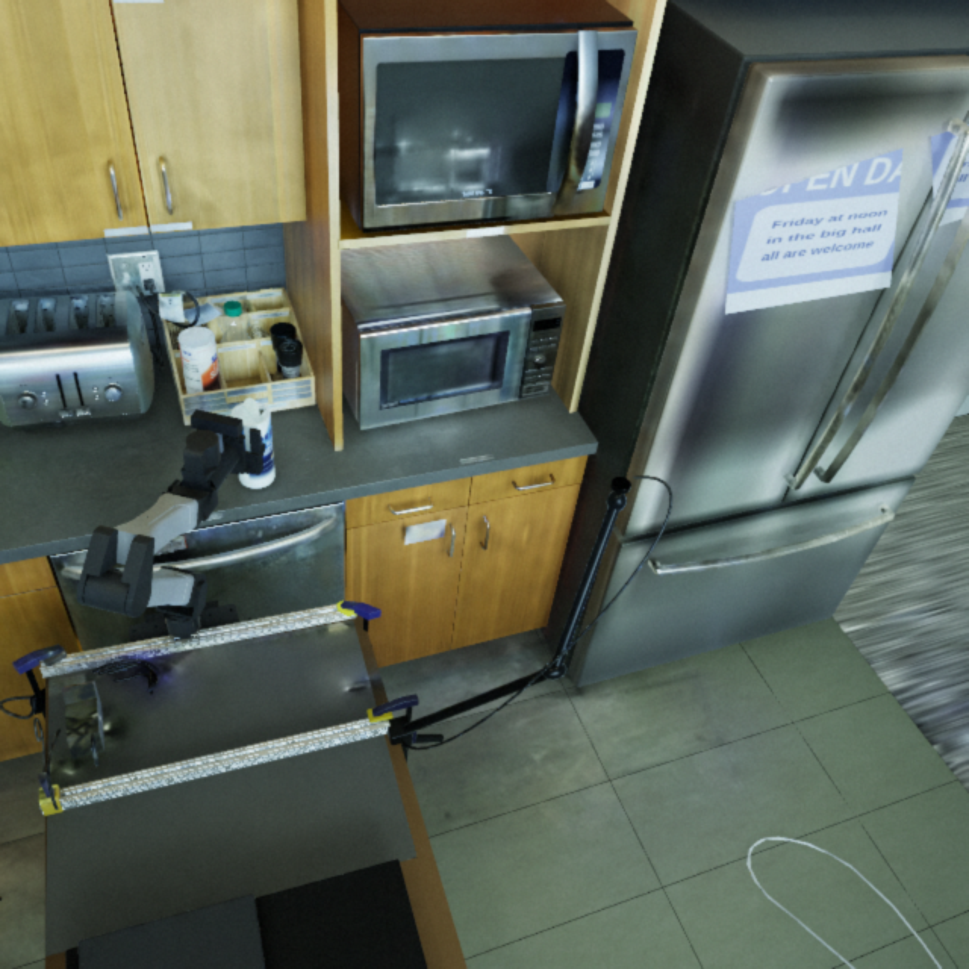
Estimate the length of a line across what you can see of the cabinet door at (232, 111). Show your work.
Real span ≈ 29.4 cm
Opposite edges: (132, 116), (301, 109)
Span in pixels = √((301 − 132)² + (116 − 109)²) = 169 px
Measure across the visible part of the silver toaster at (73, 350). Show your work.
Real span ≈ 28.8 cm
Opposite edges: (70, 295), (79, 425)
Span in pixels = √((79 − 70)² + (425 − 295)²) = 130 px
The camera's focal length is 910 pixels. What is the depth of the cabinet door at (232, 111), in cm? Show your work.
Distance from the camera = focal length × real span ÷ span in pixels = 910 × 29.4 ÷ 169 = 158.3 cm
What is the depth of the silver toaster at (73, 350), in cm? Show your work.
Distance from the camera = focal length × real span ÷ span in pixels = 910 × 28.8 ÷ 130 = 201.6 cm
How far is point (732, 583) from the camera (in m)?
2.500
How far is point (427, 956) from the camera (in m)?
1.374
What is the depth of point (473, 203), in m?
1.720
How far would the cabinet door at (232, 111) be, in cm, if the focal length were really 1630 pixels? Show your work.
Distance from the camera = focal length × real span ÷ span in pixels = 1630 × 29.4 ÷ 169 = 283.6 cm
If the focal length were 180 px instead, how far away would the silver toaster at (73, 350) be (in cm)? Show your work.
Distance from the camera = focal length × real span ÷ span in pixels = 180 × 28.8 ÷ 130 = 39.9 cm
